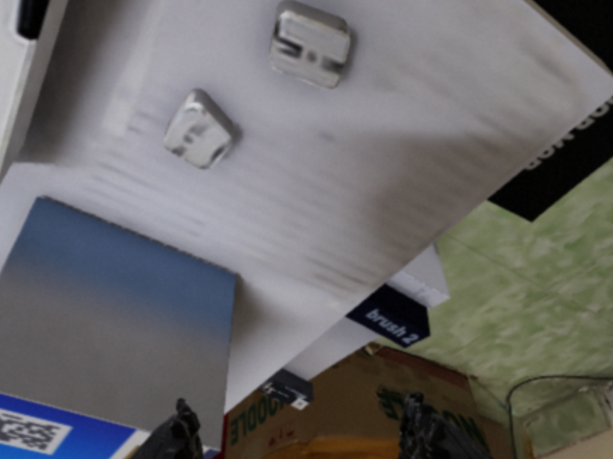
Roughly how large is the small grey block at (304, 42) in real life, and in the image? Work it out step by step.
Actual size ≈ 2.1 cm
Opposite edges: (272, 31), (346, 58)
Size in the image = sqrt((346 - 272)^2 + (58 - 31)^2) = 79 px
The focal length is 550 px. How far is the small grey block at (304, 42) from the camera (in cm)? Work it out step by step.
Depth = focal length * actual size / size in the image = 550 * 2.1 / 79 = 14.6 cm
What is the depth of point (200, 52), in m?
0.15
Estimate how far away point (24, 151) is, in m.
0.18
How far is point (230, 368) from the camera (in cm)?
27.0
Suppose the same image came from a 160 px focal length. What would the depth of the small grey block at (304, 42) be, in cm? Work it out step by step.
Depth = focal length * actual size / size in the image = 160 * 2.1 / 79 = 4.3 cm
